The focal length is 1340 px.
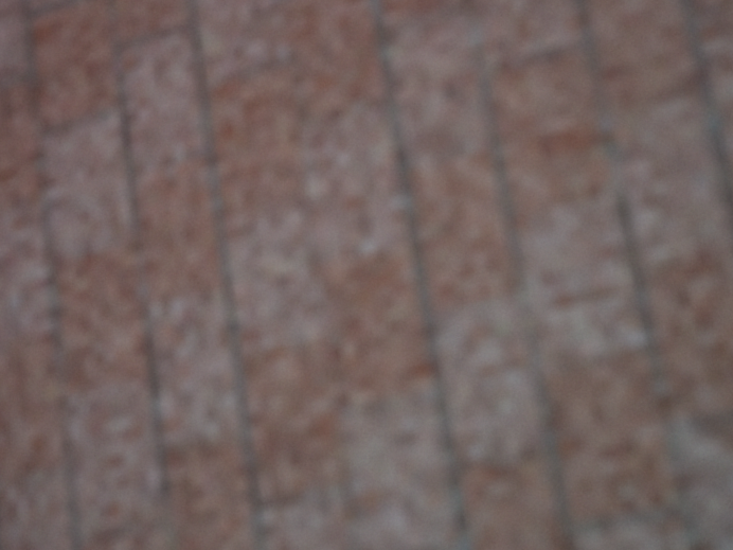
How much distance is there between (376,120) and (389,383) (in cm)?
52.8

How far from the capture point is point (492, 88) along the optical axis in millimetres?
2599

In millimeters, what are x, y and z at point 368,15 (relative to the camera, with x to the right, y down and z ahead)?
(3, -528, 2723)

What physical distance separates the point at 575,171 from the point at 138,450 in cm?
103.9

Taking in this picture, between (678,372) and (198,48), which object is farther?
(198,48)

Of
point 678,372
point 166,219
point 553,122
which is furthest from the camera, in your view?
point 166,219

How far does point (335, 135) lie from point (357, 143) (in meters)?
0.053

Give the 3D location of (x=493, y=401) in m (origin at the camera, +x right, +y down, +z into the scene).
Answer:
(0.235, 0.234, 2.483)

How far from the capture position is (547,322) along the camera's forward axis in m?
2.475

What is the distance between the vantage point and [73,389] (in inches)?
110.19

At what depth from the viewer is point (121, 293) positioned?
2.802 metres

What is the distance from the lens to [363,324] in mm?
2600

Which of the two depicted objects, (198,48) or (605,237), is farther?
(198,48)

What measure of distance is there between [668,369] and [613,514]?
27.5cm

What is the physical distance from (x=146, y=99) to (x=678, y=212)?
3.798 ft

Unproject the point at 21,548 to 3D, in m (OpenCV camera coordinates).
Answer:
(-0.711, 0.564, 2.771)

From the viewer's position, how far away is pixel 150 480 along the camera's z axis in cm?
269.7

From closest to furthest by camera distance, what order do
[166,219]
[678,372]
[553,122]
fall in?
[678,372] → [553,122] → [166,219]

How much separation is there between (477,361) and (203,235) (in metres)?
0.645

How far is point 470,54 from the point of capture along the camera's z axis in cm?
262.8

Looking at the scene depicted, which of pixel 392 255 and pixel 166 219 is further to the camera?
pixel 166 219

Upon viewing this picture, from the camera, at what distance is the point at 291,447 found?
2605mm

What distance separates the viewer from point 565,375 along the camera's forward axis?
244.5 cm
